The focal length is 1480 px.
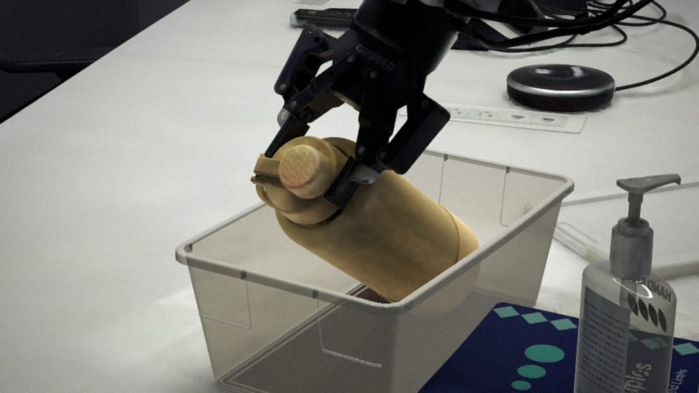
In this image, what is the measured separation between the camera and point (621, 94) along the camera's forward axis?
76.21 inches

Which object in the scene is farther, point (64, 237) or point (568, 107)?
point (568, 107)

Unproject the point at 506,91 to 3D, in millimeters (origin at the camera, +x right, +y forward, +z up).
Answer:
(205, 1941, 137)

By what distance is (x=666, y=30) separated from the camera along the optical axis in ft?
7.441

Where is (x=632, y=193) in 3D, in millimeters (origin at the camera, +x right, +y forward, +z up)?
(184, 962, 2)

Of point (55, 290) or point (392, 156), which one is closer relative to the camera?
point (392, 156)

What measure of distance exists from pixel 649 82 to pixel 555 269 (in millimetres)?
618

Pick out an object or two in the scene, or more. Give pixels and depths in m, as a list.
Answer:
- black round conference microphone (551, 94): 1.843 m
- sanitizer bottle (642, 301): 0.963 m

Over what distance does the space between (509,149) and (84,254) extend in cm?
54.8

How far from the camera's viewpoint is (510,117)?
1830mm

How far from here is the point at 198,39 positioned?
2.177 metres

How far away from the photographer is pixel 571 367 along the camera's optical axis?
43.22 inches

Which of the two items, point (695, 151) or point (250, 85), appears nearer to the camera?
point (695, 151)

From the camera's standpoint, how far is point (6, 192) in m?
1.562

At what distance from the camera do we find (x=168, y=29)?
2.233m

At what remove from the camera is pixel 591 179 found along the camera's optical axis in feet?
5.326

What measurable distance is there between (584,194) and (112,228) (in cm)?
48.4

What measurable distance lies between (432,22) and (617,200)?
0.530 meters
